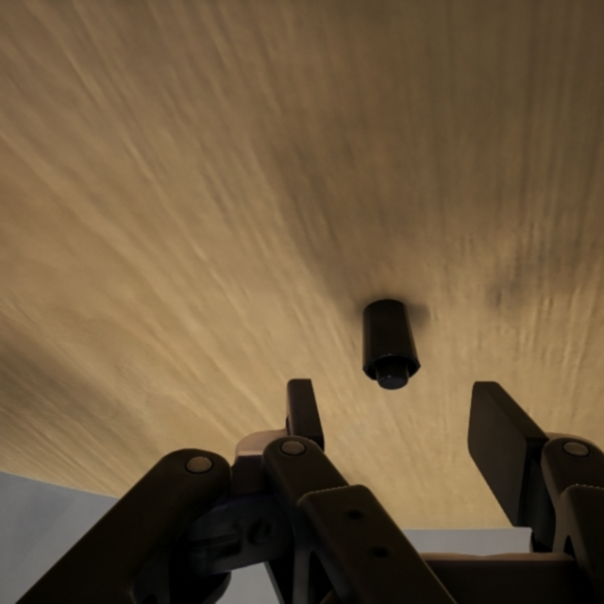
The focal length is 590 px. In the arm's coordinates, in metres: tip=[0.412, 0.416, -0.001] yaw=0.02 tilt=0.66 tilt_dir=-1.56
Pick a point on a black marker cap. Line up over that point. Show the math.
Black marker cap: at (381, 352)
Where the gripper would land: (376, 288)
Error right in the picture ≈ 0.000 m
Error up in the picture ≈ -0.005 m
Picture right, in the arm's axes = (cos(yaw), sin(yaw)) = (cos(0.02), sin(0.02)) = (1.000, 0.020)
Picture up, in the arm's axes = (-sin(yaw), cos(yaw)) = (-0.020, 1.000)
Move = error right × picture right + error up × picture up = 0.000 × (1.000, 0.020) + (-0.005) × (-0.020, 1.000) = (0.000, -0.005) m
Goal = tip + move = (0.412, 0.416) + (0.000, -0.005) = (0.412, 0.411) m
Distance to move = √(0.000² + (-0.005)²) = 0.005 m
Already lined up (within 0.02 m)? 0.005 < 0.02, so yes
